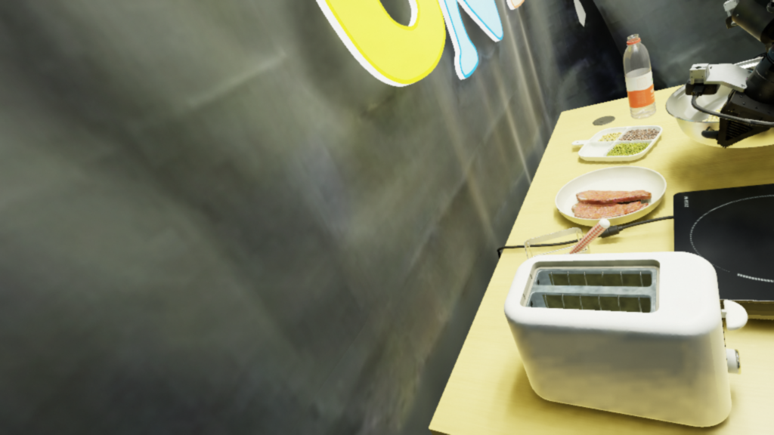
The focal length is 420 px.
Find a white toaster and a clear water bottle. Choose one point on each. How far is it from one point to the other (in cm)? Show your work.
White toaster: pixel (639, 350), depth ≈ 45.3 cm
Clear water bottle: pixel (642, 81), depth ≈ 110.9 cm
Offset in the image plane ≈ 64.4 cm
Depth offset = 110.9 − 45.3 = 65.6 cm
Straight-line distance = √(offset in the image plane² + depth offset²) = √(64.4² + 65.6²) = 91.9 cm
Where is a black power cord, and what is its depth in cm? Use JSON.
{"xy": [608, 233], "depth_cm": 79.6}
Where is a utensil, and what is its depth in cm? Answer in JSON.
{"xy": [603, 226], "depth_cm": 62.1}
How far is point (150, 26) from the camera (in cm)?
40.8
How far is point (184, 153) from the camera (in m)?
0.43
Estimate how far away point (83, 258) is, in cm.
34.5
